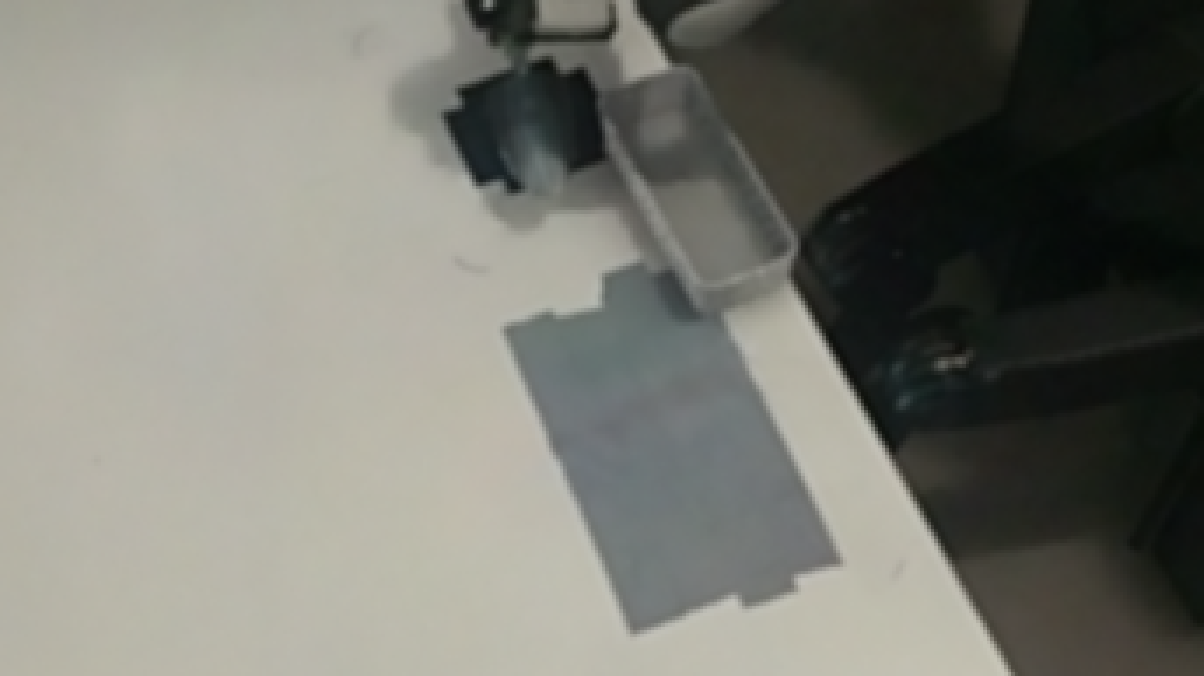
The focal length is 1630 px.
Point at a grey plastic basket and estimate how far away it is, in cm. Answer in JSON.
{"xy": [754, 243], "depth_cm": 151.8}
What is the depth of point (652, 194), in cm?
155.4
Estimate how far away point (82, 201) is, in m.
1.606
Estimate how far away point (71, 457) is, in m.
1.460
